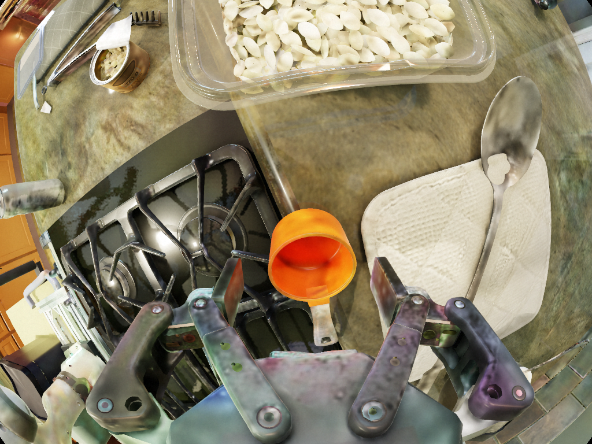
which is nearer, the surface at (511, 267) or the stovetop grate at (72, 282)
the surface at (511, 267)
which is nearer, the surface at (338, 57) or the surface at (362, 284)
the surface at (338, 57)
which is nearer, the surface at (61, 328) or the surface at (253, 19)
the surface at (253, 19)
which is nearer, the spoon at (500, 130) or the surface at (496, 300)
the spoon at (500, 130)
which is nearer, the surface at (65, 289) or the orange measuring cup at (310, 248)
the orange measuring cup at (310, 248)
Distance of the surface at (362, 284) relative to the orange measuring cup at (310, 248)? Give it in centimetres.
5.3 cm
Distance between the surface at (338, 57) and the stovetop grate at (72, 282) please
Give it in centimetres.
55.9 cm
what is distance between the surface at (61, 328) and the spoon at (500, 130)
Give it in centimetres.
111.8 cm
